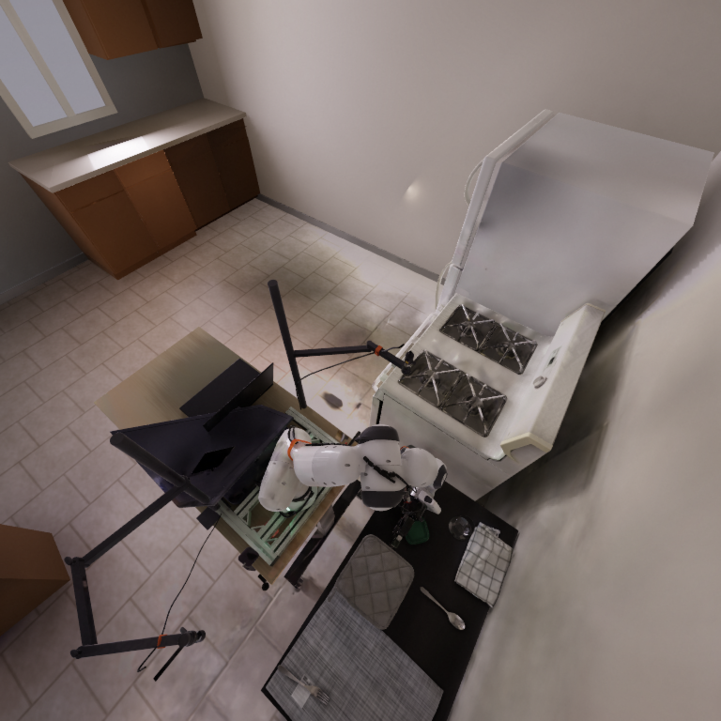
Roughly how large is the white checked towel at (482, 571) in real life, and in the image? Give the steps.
Physical size: about 24.7 cm
Edges: (473, 595), (498, 530)
Size in the image = sqrt((498 - 473)^2 + (595 - 530)^2) = 70 px
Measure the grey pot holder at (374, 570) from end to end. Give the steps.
Physical size: about 21.4 cm
Edges: (345, 565), (404, 597)
Size in the image = sqrt((404 - 345)^2 + (597 - 565)^2) = 67 px
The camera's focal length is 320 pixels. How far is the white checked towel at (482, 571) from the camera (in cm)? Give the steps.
Depth = focal length * physical size / size in the image = 320 * 24.7 / 70 = 112.9 cm
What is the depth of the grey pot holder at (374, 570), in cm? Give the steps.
Depth = focal length * physical size / size in the image = 320 * 21.4 / 67 = 102.2 cm
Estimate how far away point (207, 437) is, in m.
1.311
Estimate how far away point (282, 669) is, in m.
1.016
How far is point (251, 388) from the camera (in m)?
1.384
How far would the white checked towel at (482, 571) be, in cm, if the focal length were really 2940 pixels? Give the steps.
Depth = focal length * physical size / size in the image = 2940 * 24.7 / 70 = 1037.4 cm
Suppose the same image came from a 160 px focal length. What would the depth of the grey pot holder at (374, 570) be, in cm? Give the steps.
Depth = focal length * physical size / size in the image = 160 * 21.4 / 67 = 51.1 cm
